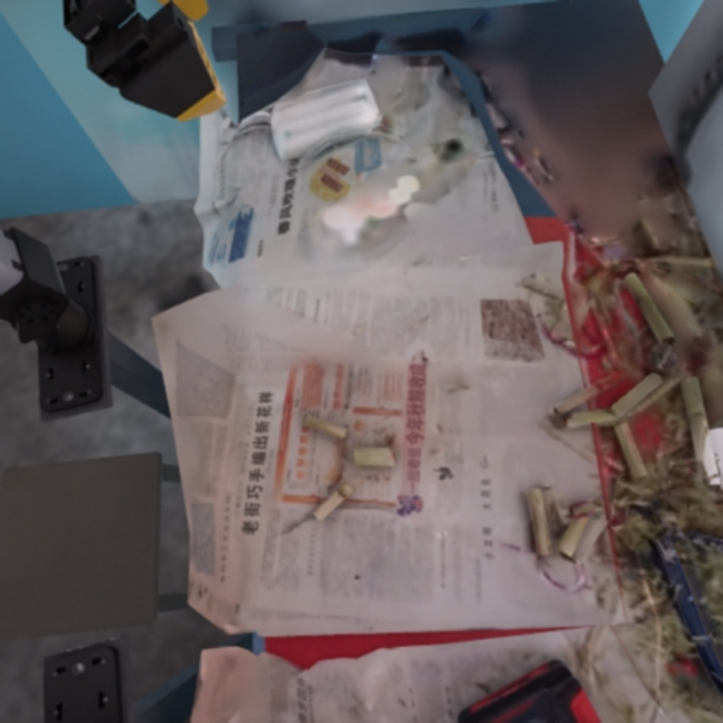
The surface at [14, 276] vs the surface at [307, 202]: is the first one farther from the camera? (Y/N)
N

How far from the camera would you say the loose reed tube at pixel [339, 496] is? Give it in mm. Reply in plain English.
The distance from the camera to the loose reed tube at pixel [339, 496] comes out to 548 millimeters.

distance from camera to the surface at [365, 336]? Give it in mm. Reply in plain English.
From the look of it, the surface at [365, 336] is 625 millimeters from the camera.

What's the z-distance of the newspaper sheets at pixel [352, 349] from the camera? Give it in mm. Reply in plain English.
The newspaper sheets at pixel [352, 349] are at a depth of 620 millimeters.

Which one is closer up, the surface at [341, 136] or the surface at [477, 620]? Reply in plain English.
Checking the surface at [341, 136] against the surface at [477, 620], the one with less depth is the surface at [477, 620].

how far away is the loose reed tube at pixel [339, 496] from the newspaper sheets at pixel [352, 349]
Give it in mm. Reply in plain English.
The distance from the newspaper sheets at pixel [352, 349] to the loose reed tube at pixel [339, 496] is 177 millimeters.

